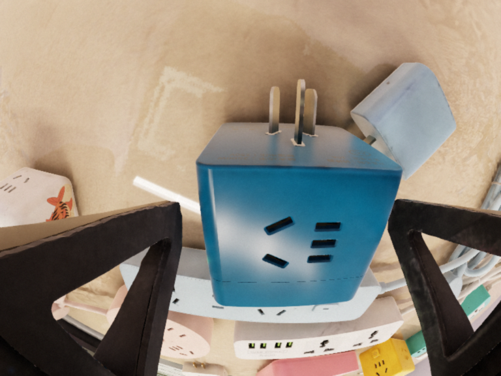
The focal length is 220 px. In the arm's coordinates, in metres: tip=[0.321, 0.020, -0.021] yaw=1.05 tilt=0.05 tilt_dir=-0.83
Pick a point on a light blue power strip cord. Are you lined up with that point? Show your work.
Light blue power strip cord: pixel (444, 269)
Where the gripper would land: (281, 171)
Offset right in the picture ≈ 0.151 m
Offset up in the picture ≈ -0.076 m
Picture right, in the arm's axes = (cos(yaw), sin(yaw)) = (cos(1.05), sin(1.05)) = (0.498, 0.867)
Picture up, in the arm's axes = (-sin(yaw), cos(yaw)) = (-0.867, 0.498)
Move = offset right × picture right + offset up × picture up = 0.151 × (0.498, 0.867) + (-0.076) × (-0.867, 0.498) = (0.141, 0.093) m
Goal = tip + move = (0.321, 0.020) + (0.141, 0.093) = (0.462, 0.113) m
Length of the move = √(0.141² + 0.093²) = 0.169 m
Lined up (within 0.02 m)? 0.169 ≥ 0.02, so no
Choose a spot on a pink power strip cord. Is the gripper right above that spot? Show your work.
Pink power strip cord: pixel (97, 309)
Where the gripper would land: (281, 171)
Offset right in the picture ≈ -0.172 m
Offset up in the picture ≈ -0.142 m
Picture right, in the arm's axes = (cos(yaw), sin(yaw)) = (cos(1.05), sin(1.05)) = (0.498, 0.867)
Picture up, in the arm's axes = (-sin(yaw), cos(yaw)) = (-0.867, 0.498)
Move = offset right × picture right + offset up × picture up = -0.172 × (0.498, 0.867) + (-0.142) × (-0.867, 0.498) = (0.037, -0.220) m
Goal = tip + move = (0.321, 0.020) + (0.037, -0.220) = (0.358, -0.200) m
Length of the move = √(0.037² + (-0.220)²) = 0.223 m
Lined up (within 0.02 m)? 0.223 ≥ 0.02, so no
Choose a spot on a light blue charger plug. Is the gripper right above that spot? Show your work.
Light blue charger plug: pixel (413, 109)
Where the gripper would land: (281, 171)
Offset right in the picture ≈ 0.053 m
Offset up in the picture ≈ 0.042 m
Picture right, in the arm's axes = (cos(yaw), sin(yaw)) = (cos(1.05), sin(1.05)) = (0.498, 0.867)
Picture up, in the arm's axes = (-sin(yaw), cos(yaw)) = (-0.867, 0.498)
Move = offset right × picture right + offset up × picture up = 0.053 × (0.498, 0.867) + 0.042 × (-0.867, 0.498) = (-0.010, 0.067) m
Goal = tip + move = (0.321, 0.020) + (-0.010, 0.067) = (0.311, 0.087) m
Length of the move = √((-0.010)² + 0.067²) = 0.068 m
Lined up (within 0.02 m)? 0.068 ≥ 0.02, so no
